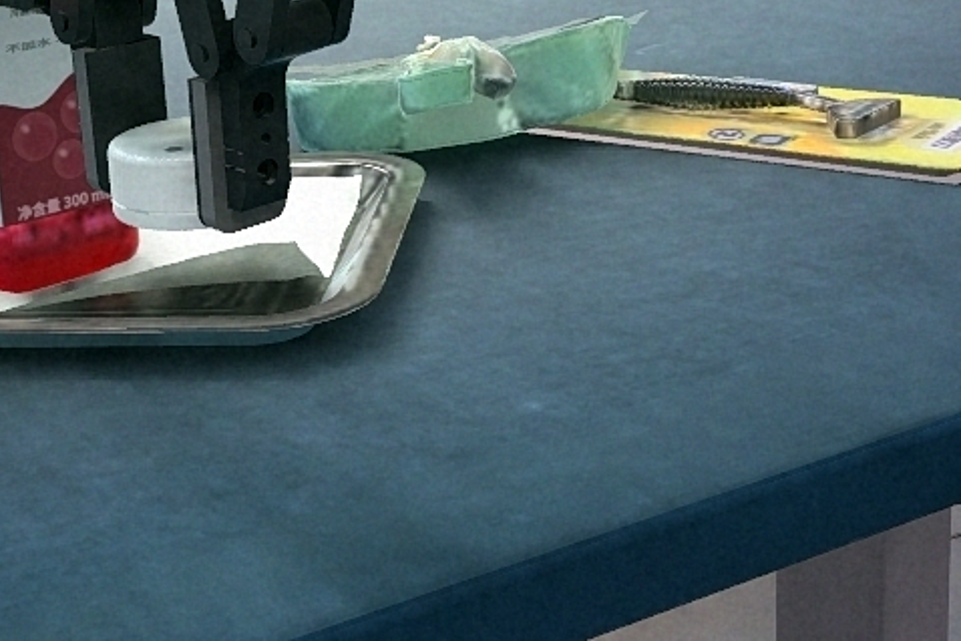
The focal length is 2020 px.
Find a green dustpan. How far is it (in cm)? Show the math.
Position in the image: (571, 79)
Endpoints: (291, 112), (621, 65)
Apparent size = sqrt((621 - 291)^2 + (112 - 65)^2) = 333 px
True size ≈ 13.1 cm
Distance = focal length * true size / apparent size = 2020 * 13.1 / 333 = 79.5 cm
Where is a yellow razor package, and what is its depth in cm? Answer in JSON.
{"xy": [694, 107], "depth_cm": 81.3}
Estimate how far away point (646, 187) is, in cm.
73.9
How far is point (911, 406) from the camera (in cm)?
53.2
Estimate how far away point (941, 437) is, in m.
0.52
